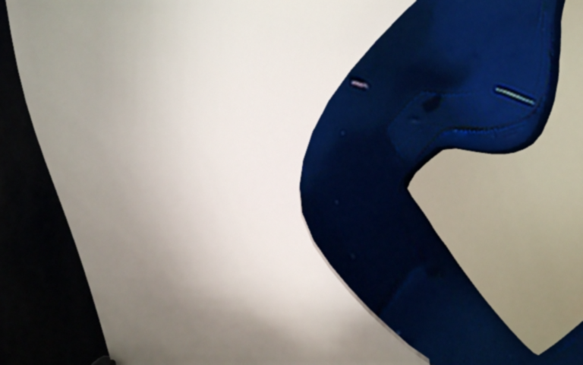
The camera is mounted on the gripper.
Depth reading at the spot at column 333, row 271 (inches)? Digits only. 3.8
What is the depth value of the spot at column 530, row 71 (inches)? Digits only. 11.3
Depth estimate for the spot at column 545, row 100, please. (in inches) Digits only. 11.2
